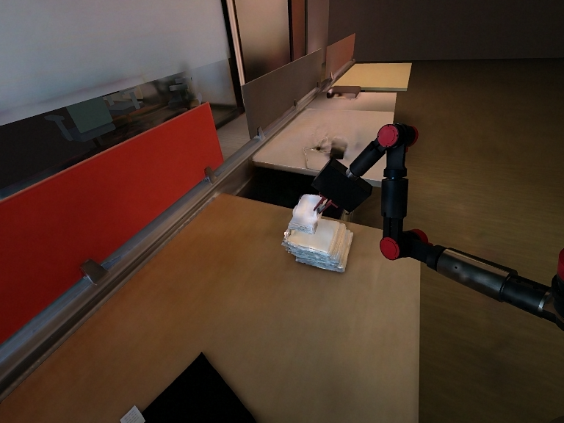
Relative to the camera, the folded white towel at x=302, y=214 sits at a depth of 30.0 inches.
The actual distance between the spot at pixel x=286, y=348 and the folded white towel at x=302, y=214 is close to 15.0 inches.
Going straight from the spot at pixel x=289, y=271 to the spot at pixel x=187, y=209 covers 22.0 inches.
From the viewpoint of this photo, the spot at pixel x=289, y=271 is 31.7 inches away.
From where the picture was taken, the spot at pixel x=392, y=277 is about 29.7 inches away.
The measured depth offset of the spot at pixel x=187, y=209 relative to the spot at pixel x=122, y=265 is 9.0 inches.
